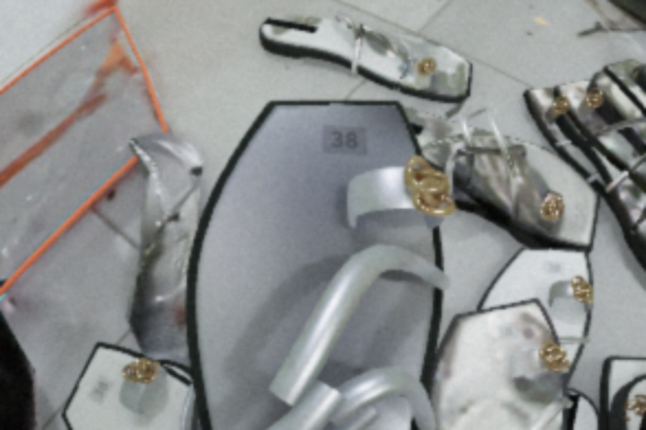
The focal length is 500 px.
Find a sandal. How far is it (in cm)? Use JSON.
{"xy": [385, 62], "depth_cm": 53.1}
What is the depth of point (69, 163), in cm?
46.6
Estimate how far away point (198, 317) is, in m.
0.152
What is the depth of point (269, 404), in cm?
14.1
